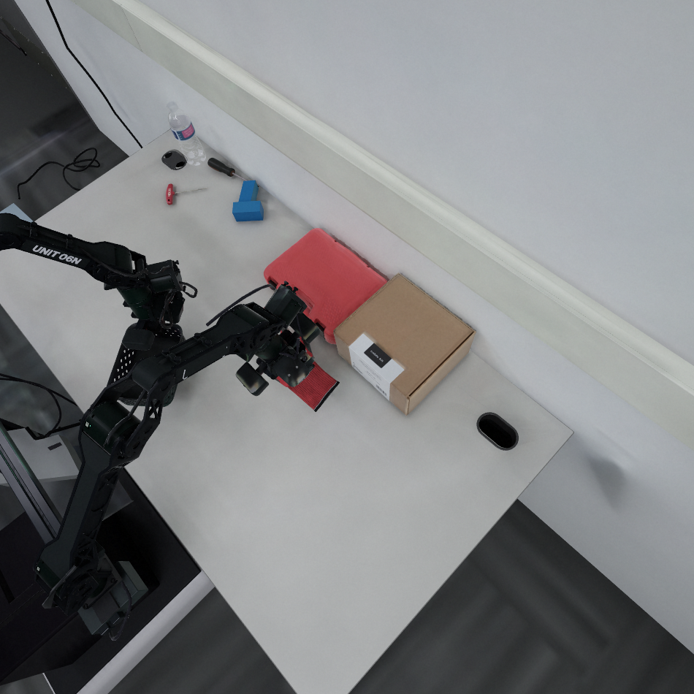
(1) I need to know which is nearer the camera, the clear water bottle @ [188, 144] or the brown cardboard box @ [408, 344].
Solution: The brown cardboard box.
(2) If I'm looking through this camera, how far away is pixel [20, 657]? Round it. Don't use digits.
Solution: One hundred eleven centimetres.
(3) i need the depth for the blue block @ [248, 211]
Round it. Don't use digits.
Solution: One hundred thirty-six centimetres.
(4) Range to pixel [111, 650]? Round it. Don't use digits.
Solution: One hundred thirty-eight centimetres.
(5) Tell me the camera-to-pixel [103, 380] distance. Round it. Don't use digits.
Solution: One hundred twenty-one centimetres.
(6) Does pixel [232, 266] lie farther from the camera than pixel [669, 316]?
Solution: Yes.
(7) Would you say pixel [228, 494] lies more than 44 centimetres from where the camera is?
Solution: Yes.
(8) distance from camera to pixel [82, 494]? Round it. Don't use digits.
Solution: Sixty-six centimetres.
